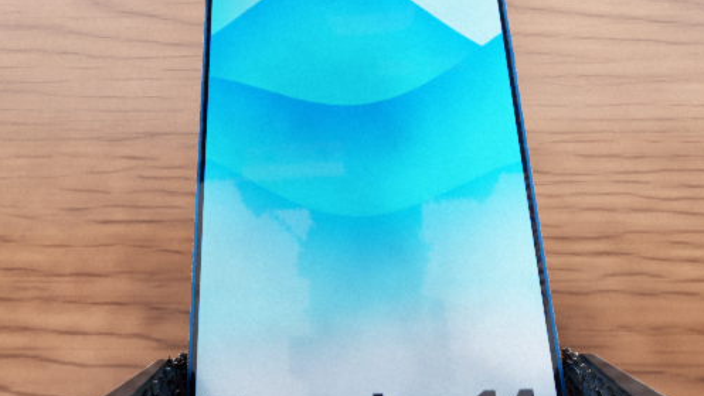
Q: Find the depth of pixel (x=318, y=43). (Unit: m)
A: approximately 0.118 meters
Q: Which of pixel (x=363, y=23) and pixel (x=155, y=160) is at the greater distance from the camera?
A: pixel (x=155, y=160)
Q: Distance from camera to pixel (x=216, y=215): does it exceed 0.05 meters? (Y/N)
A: Y
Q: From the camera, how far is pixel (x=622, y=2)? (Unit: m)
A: approximately 0.244 meters
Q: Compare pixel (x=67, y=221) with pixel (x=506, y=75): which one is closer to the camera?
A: pixel (x=506, y=75)
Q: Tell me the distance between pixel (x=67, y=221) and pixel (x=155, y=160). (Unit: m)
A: approximately 0.041 meters
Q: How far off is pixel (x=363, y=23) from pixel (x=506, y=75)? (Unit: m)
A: approximately 0.037 meters
